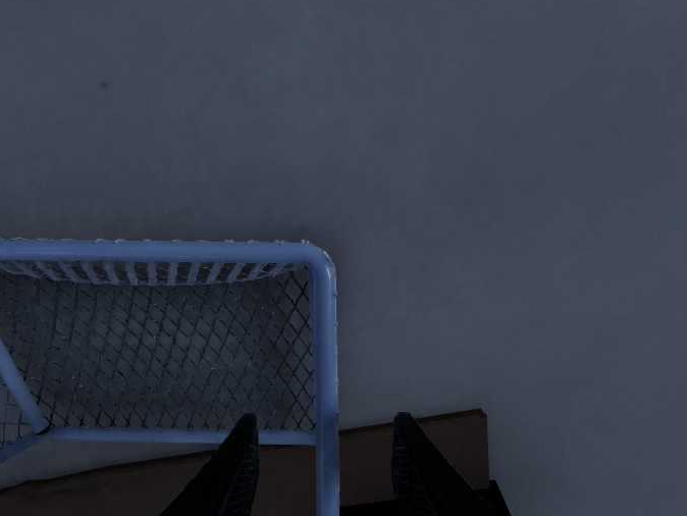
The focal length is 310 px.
Question: How far away from the viewer does the goal at (153, 251) sit? (Unit: millimetres) Use a full sentence.
Answer: The goal at (153, 251) appears at a camera distance of 113 millimetres.

Question: Next, the distance between the goal at (153, 251) and the point at (355, 357). (Unit: millimetres) Use a full sentence.
Answer: The estimated distance from the point at (355, 357) to the goal at (153, 251) is 130 millimetres.

Question: Camera-to-point at (542, 82) range? (Unit: millimetres) Use a full sentence.
Answer: From where the picture was taken, the point at (542, 82) is about 129 millimetres away.

Question: Which is closer to where the photo was taken from, the point at (1, 245) or the point at (589, 188)? Use a full sentence.
Answer: Between the point at (1, 245) and the point at (589, 188), the lens is nearest to the point at (1, 245).

Question: How do the point at (355, 357) and the point at (183, 21) compare, which is closer to the camera? Use a full sentence.
Answer: Between the point at (355, 357) and the point at (183, 21), the lens is nearest to the point at (183, 21).

Question: For this image, determine the depth of the point at (577, 446). (Unit: millimetres) Use a full sentence.
Answer: Seen from the camera, the point at (577, 446) lies at a depth of 246 millimetres.

Question: For this image, determine the depth of the point at (546, 380). (Unit: millimetres) Use a full sentence.
Answer: From the lens, the point at (546, 380) is about 212 millimetres away.

